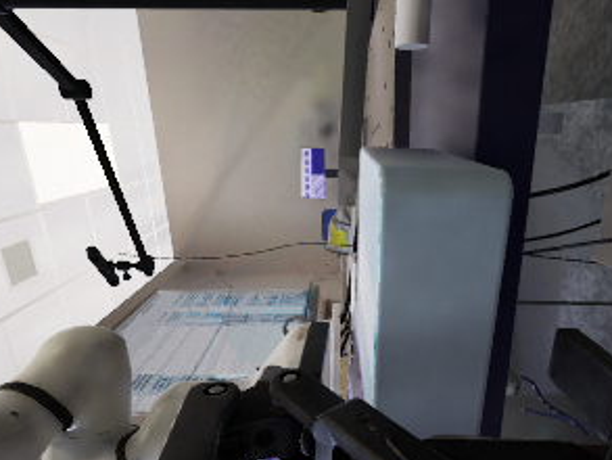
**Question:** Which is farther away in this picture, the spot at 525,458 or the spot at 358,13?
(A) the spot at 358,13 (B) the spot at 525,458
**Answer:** A

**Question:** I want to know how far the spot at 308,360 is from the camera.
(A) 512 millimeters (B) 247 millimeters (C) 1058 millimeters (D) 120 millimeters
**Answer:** D

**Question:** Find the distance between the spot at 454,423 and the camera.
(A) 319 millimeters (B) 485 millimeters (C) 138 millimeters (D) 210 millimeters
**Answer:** C

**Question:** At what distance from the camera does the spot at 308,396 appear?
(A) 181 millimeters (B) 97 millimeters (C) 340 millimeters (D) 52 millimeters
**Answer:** B

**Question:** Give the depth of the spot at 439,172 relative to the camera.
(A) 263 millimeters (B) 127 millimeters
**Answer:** B

